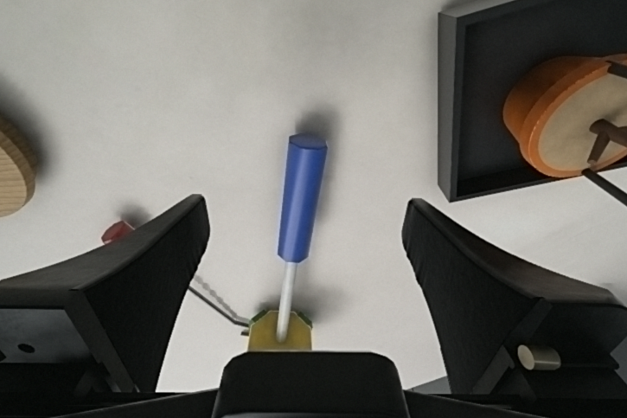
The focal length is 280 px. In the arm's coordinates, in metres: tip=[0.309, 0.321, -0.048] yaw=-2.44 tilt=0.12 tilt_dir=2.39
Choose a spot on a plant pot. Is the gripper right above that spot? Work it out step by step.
Plant pot: pixel (590, 130)
Going straight down, the gripper lands at: (306, 169)
Error right in the picture: about 0.126 m
Error up in the picture: about 0.035 m
Picture right, in the arm's axes = (cos(yaw), sin(yaw)) = (cos(-2.44), sin(-2.44)) = (-0.764, -0.645)
Picture up, in the arm's axes = (-sin(yaw), cos(yaw)) = (0.645, -0.764)
Move = error right * picture right + error up * picture up = 0.126 * (-0.764, -0.645) + 0.035 * (0.645, -0.764) = (-0.074, -0.108) m
Goal = tip + move = (0.309, 0.321) + (-0.074, -0.108) = (0.235, 0.213) m
Length of the move = sqrt((-0.074)^2 + (-0.108)^2) = 0.131 m
Lined up (within 0.02 m)? 0.131 >= 0.02, so no
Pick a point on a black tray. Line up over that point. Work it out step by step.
Black tray: pixel (483, 63)
Going straight down, the gripper lands at: (306, 169)
Error right in the picture: about 0.087 m
Error up in the picture: about 0.053 m
Picture right, in the arm's axes = (cos(yaw), sin(yaw)) = (cos(-2.44), sin(-2.44)) = (-0.764, -0.645)
Picture up, in the arm's axes = (-sin(yaw), cos(yaw)) = (0.645, -0.764)
Move = error right * picture right + error up * picture up = 0.087 * (-0.764, -0.645) + 0.053 * (0.645, -0.764) = (-0.032, -0.097) m
Goal = tip + move = (0.309, 0.321) + (-0.032, -0.097) = (0.277, 0.224) m
Length of the move = sqrt((-0.032)^2 + (-0.097)^2) = 0.102 m
Lined up already (within 0.02 m)? 0.102 >= 0.02, so no
